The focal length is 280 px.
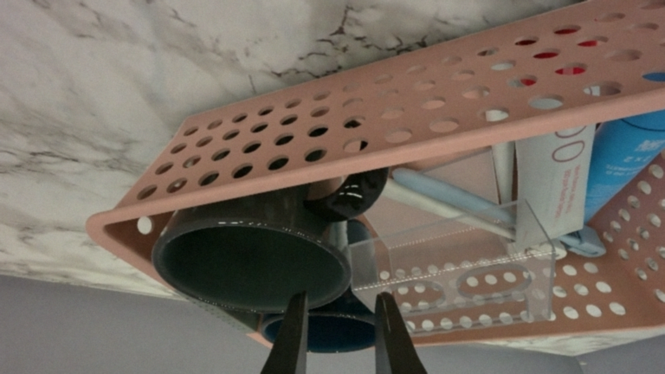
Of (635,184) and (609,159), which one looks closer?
(609,159)

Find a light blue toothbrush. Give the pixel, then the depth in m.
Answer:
(454, 194), 0.195 m

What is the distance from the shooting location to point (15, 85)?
0.160m

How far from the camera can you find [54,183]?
0.218 meters

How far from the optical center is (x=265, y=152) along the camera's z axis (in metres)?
0.112

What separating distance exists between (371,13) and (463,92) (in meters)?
0.062

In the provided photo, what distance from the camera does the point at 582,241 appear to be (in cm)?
21.9

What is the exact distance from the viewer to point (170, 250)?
0.132 meters

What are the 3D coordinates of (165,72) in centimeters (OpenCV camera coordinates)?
(-9.1, -6.3, 15.3)

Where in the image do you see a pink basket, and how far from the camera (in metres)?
(426, 106), 0.164 metres

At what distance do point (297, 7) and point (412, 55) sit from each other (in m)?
0.059

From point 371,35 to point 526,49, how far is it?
0.067 m

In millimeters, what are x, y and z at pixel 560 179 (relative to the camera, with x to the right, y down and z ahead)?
(126, -4, 156)

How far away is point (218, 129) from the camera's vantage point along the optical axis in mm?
143

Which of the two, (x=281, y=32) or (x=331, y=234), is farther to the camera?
(x=281, y=32)

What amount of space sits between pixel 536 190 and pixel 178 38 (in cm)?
21.5

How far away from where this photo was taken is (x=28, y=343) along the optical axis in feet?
1.025

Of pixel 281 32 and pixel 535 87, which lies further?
pixel 281 32

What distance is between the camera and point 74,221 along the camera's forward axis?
0.253m
